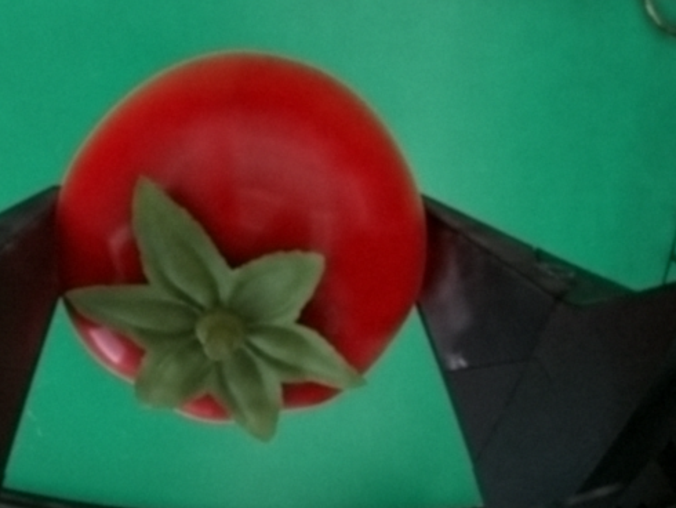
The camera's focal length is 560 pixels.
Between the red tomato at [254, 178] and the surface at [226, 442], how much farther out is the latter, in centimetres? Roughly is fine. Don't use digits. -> twenty-five centimetres
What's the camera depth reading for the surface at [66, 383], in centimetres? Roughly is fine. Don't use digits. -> twenty-nine centimetres
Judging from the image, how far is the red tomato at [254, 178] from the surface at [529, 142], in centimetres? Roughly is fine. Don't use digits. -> twenty-six centimetres
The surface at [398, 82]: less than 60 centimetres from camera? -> yes
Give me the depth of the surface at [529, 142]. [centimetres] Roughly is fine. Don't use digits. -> thirty centimetres
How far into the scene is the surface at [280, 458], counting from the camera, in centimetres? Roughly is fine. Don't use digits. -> thirty-four centimetres
